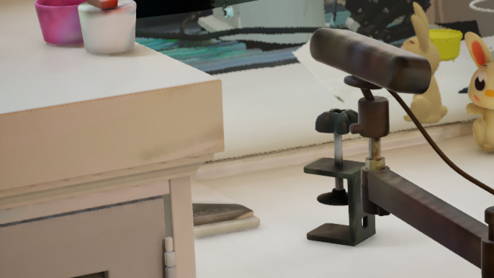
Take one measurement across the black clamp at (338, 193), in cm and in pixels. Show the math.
Physical size ≈ 13.0 cm
Edges: (334, 108), (341, 244)
Size in the image = √((341 − 334)² + (244 − 108)²) = 136 px
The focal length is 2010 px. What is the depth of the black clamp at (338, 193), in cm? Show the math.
Distance from the camera = focal length × physical size ÷ size in the image = 2010 × 13.0 ÷ 136 = 192.1 cm
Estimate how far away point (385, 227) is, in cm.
197.1
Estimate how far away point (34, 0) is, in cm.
200.8
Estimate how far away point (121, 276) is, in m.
1.67
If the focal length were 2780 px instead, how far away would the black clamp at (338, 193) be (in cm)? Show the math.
Distance from the camera = focal length × physical size ÷ size in the image = 2780 × 13.0 ÷ 136 = 265.7 cm
